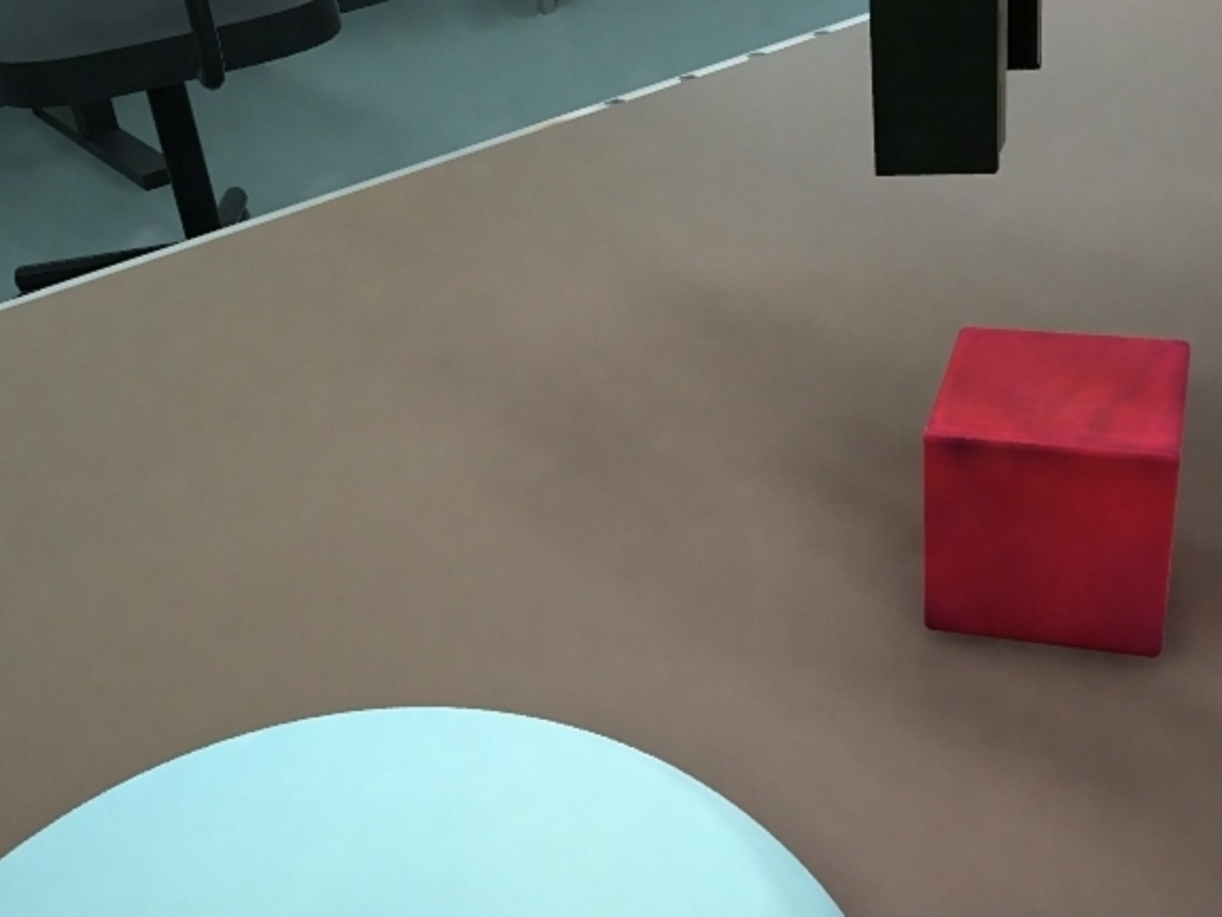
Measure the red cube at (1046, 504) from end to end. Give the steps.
Physical size ≈ 6.8 cm
Edge pixels: (1033, 643), (1063, 333)
Size in the image = √((1063 − 1033)² + (643 − 333)²) = 311 px
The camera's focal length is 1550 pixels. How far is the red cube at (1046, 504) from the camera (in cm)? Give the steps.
Depth = focal length × physical size / size in the image = 1550 × 6.8 / 311 = 33.9 cm
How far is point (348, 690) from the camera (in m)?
0.341
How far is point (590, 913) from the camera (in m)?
0.248
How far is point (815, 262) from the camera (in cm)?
50.6
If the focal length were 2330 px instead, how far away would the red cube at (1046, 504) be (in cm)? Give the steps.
Depth = focal length × physical size / size in the image = 2330 × 6.8 / 311 = 50.9 cm
